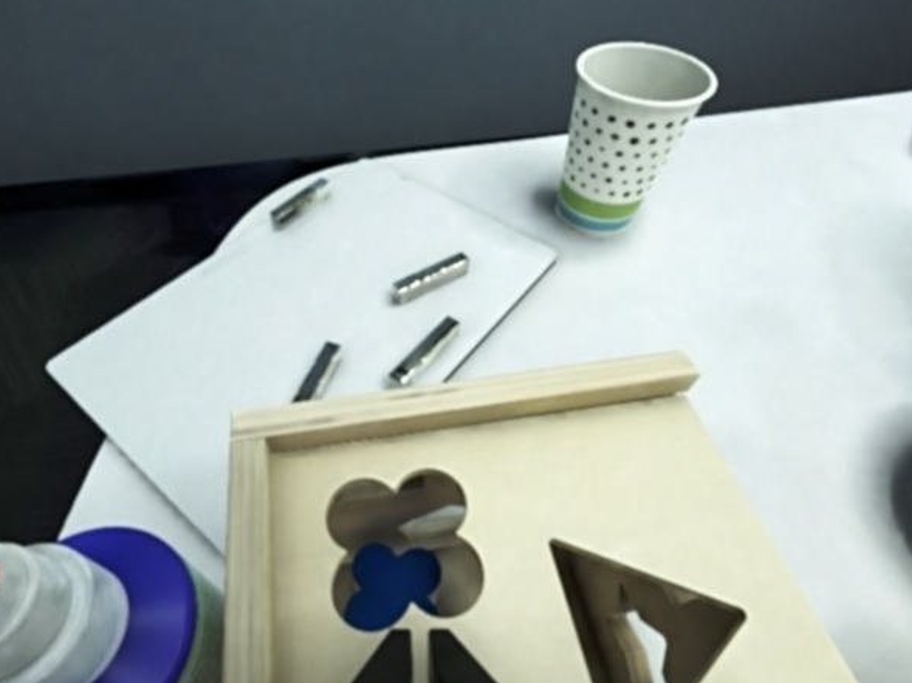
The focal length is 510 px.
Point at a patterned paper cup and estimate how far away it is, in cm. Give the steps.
Pixel: (621, 168)
Edge pixels: (573, 105), (664, 164)
Size in pixels = √((664 − 573)² + (164 − 105)²) = 108 px
Physical size ≈ 7.6 cm
Depth = focal length × physical size / size in pixels = 510 × 7.6 / 108 = 35.9 cm
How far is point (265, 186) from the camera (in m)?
1.736
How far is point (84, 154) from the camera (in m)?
1.542
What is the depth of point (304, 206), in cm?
40.5
